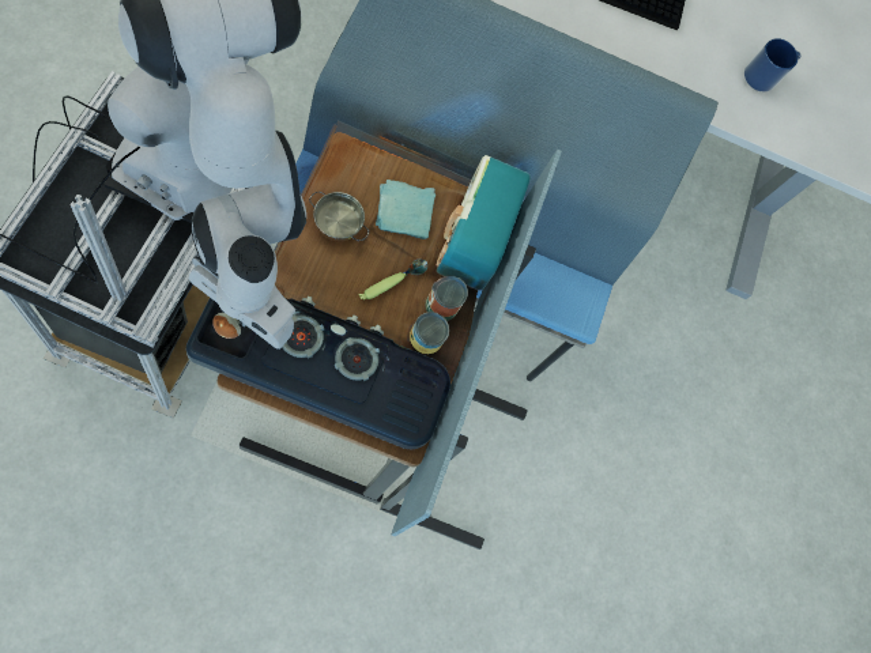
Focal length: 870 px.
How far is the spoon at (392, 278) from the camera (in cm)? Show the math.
Real size ≈ 15.1 cm
Edge pixels: (359, 295), (427, 262)
Apparent size = √((427 − 359)² + (295 − 262)²) = 76 px
Distance = focal length × real size ÷ apparent size = 870 × 15.1 ÷ 76 = 172.9 cm
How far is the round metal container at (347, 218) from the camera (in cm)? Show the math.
Real size ≈ 10.0 cm
Edge pixels: (314, 217), (364, 214)
Apparent size = √((364 − 314)² + (217 − 214)²) = 50 px
Distance = focal length × real size ÷ apparent size = 870 × 10.0 ÷ 50 = 174.0 cm
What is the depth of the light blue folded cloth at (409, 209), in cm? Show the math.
Real size ≈ 10.8 cm
Edge pixels: (378, 205), (431, 213)
Apparent size = √((431 − 378)² + (213 − 205)²) = 54 px
Distance = focal length × real size ÷ apparent size = 870 × 10.8 ÷ 54 = 174.0 cm
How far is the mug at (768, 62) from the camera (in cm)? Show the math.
Real size ≈ 7.7 cm
Edge pixels: (758, 53), (783, 76)
Apparent size = √((783 − 758)² + (76 − 53)²) = 34 px
Distance = focal length × real size ÷ apparent size = 870 × 7.7 ÷ 34 = 197.0 cm
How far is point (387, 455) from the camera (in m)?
1.613
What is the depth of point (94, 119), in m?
1.712
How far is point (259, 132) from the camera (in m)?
1.097
